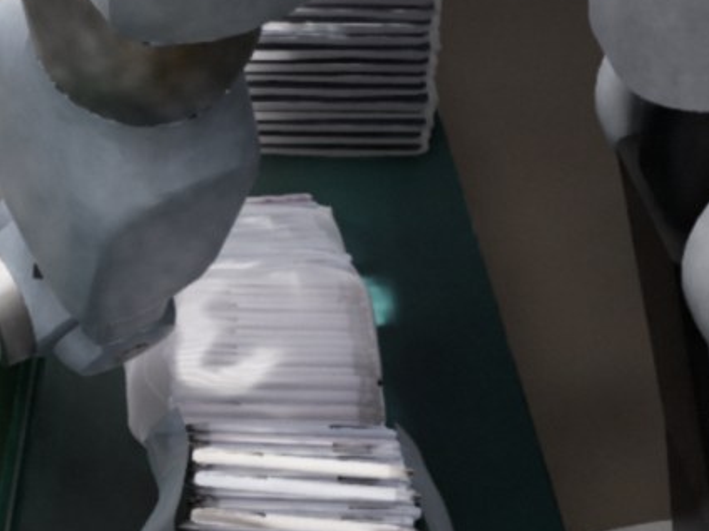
The surface at <547, 456> — depth? Reply in plain English.
Looking through the camera, the surface at <547, 456> is about 6.1 feet away.
Tell me if the surface at <507, 318> is farther away than the surface at <229, 72>. Reply YES or NO.
YES.
What depth would a depth sensor at the camera report for the surface at <592, 216>? Reply in plain English.
From the viewpoint of this photo, the surface at <592, 216> is 7.7 feet away.
Can you tell me whether the surface at <561, 121> or the surface at <545, 306> is closer to the camera? Reply in plain English.
The surface at <561, 121> and the surface at <545, 306> differ in depth, and the closer of them is the surface at <545, 306>.
Need depth of the surface at <96, 333> from the camera. Reply in plain English.
Looking through the camera, the surface at <96, 333> is about 2.0 feet away.
